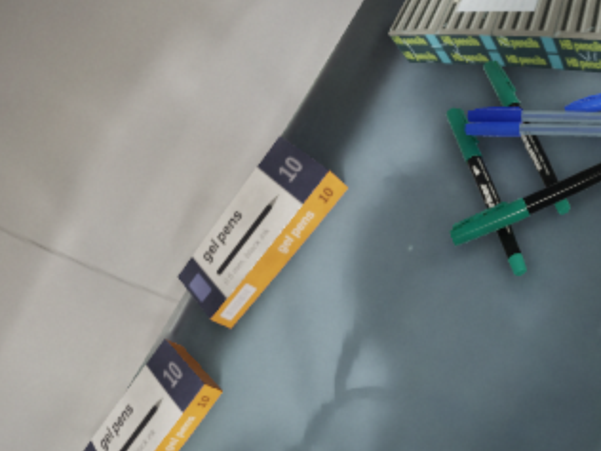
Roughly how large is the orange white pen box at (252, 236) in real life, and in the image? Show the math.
True size: about 15.6 cm
Edge pixels: (198, 303), (315, 160)
Size in the image = sqrt((315 - 198)^2 + (303 - 160)^2) = 185 px
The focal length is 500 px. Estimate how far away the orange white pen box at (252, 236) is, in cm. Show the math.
Depth = focal length * true size / size in the image = 500 * 15.6 / 185 = 42.2 cm
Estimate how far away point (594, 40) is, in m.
0.272
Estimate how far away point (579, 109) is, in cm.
28.5
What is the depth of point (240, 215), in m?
0.432
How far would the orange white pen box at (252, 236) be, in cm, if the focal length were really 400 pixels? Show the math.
Depth = focal length * true size / size in the image = 400 * 15.6 / 185 = 33.7 cm
